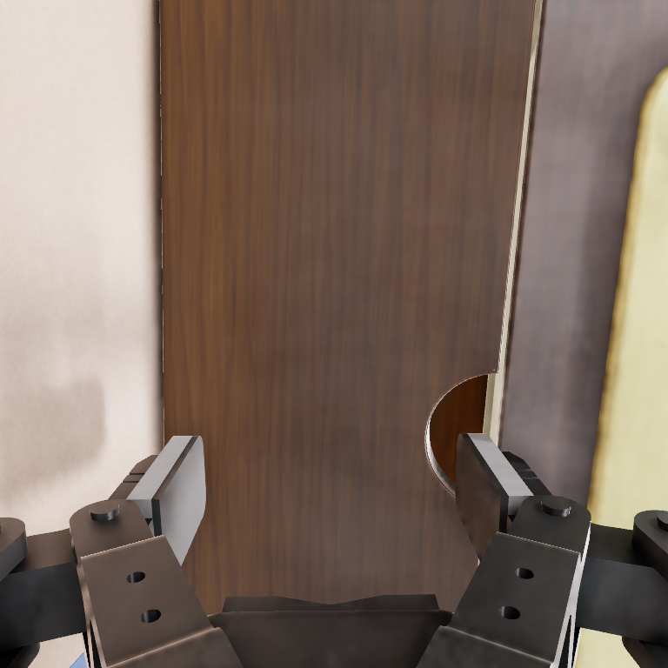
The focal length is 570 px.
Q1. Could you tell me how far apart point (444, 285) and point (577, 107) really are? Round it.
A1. 0.06 m

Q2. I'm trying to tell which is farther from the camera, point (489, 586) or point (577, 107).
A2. Point (577, 107)

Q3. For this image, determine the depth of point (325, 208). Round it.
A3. 0.16 m

